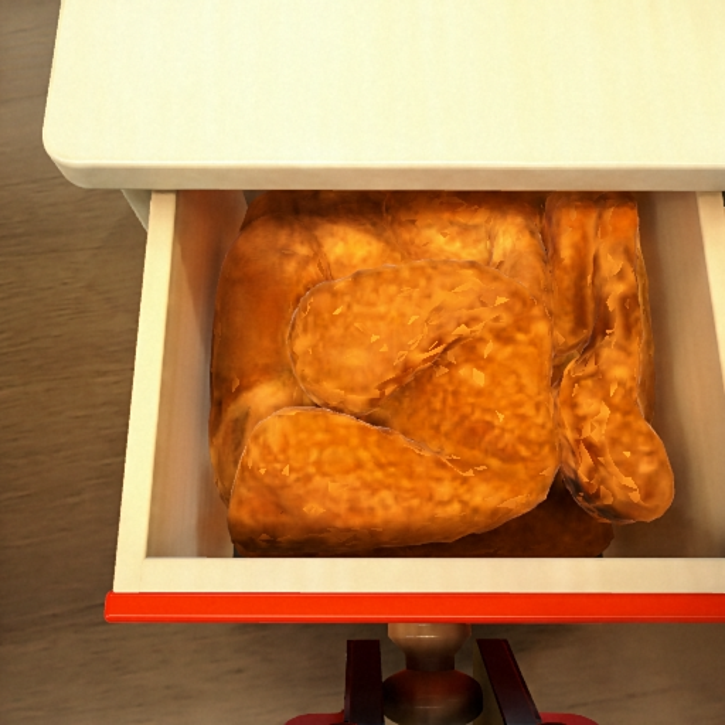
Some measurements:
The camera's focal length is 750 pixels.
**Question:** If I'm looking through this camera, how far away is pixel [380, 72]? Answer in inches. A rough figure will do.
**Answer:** 6 in.

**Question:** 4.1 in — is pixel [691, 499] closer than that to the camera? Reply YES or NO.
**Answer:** NO.

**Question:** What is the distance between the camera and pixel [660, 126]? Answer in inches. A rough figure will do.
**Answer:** 5 in.

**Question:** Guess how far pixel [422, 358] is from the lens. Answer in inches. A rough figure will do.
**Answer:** 6 in.

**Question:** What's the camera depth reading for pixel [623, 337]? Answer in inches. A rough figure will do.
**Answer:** 6 in.

